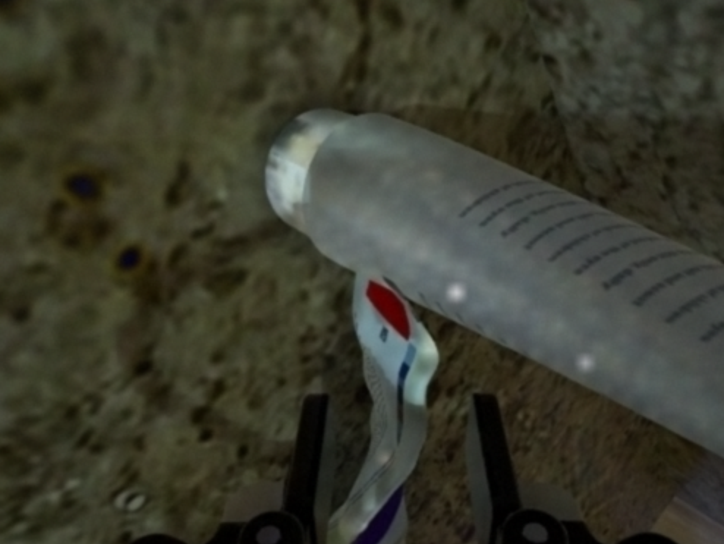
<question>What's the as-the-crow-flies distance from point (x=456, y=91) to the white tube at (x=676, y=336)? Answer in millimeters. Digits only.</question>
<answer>137</answer>
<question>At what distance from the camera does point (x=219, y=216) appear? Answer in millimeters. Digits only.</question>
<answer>165</answer>
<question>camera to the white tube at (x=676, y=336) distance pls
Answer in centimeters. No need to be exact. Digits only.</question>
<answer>8</answer>
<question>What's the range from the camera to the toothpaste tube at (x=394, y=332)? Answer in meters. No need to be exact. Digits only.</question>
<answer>0.16</answer>
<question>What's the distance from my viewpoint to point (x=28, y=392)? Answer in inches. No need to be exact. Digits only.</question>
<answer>6</answer>
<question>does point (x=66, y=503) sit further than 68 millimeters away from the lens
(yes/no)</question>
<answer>yes</answer>
